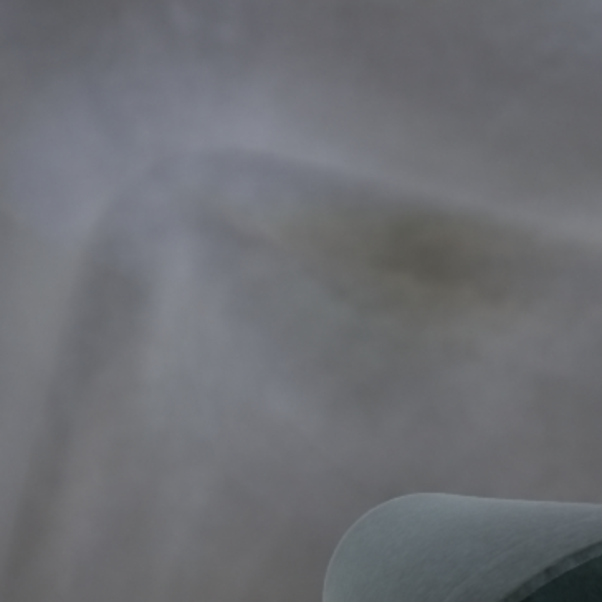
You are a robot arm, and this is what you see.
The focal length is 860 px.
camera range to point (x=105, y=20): 17.2 cm
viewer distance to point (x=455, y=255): 29.8 cm
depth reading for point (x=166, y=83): 21.1 cm
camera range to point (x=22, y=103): 17.4 cm
